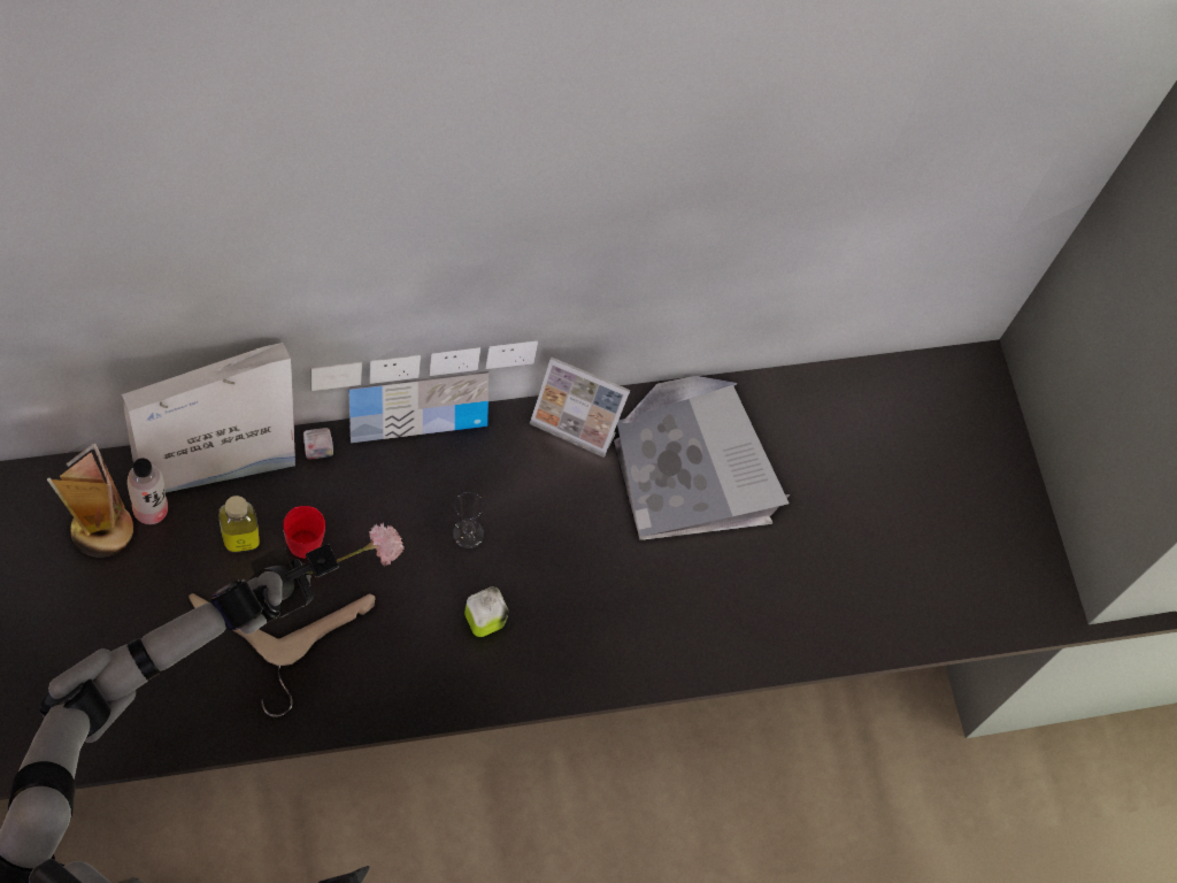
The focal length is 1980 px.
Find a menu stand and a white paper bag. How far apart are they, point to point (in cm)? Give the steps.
Menu stand: pixel (592, 407), depth ≈ 349.2 cm
White paper bag: pixel (207, 415), depth ≈ 325.6 cm
Gap across the image ≈ 63.4 cm
Depth gap = 349.2 - 325.6 = 23.6 cm
Straight-line distance = sqrt(gap across the image^2 + depth gap^2) = sqrt(63.4^2 + 23.6^2) = 67.6 cm
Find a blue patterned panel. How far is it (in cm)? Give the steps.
Position in the image: (406, 409)
Edge pixels: (349, 415), (488, 398)
Apparent span = sqrt((488 - 349)^2 + (415 - 398)^2) = 140 px
True span ≈ 24.9 cm
Depth = focal length * true span / apparent span = 1980 * 24.9 / 140 = 352.2 cm
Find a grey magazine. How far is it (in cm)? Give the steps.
Position in the image: (722, 474)
Edge pixels: (677, 379), (717, 529)
Apparent span = sqrt((717 - 677)^2 + (529 - 379)^2) = 155 px
True span ≈ 29.9 cm
Depth = focal length * true span / apparent span = 1980 * 29.9 / 155 = 381.9 cm
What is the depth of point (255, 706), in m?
3.325
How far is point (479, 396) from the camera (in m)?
3.527
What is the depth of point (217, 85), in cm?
255.6
